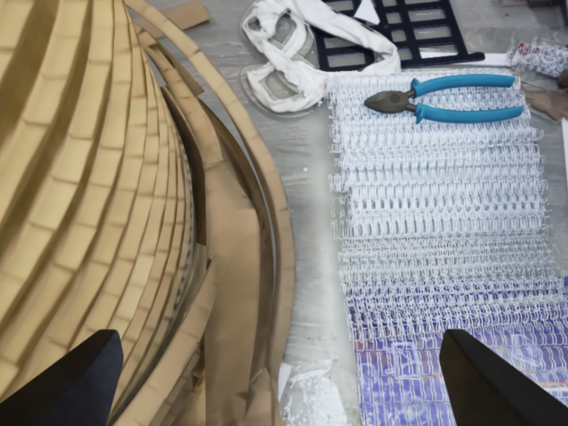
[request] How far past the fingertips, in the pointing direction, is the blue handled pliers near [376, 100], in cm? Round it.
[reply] 34 cm
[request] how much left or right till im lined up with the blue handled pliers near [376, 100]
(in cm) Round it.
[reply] 9 cm right
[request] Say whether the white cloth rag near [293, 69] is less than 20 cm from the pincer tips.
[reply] nope
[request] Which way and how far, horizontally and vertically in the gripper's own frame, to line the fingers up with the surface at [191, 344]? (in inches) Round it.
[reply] 2 in left, 4 in down
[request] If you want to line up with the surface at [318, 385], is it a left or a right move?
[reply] right
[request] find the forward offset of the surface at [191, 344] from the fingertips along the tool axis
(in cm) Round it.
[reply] 11 cm
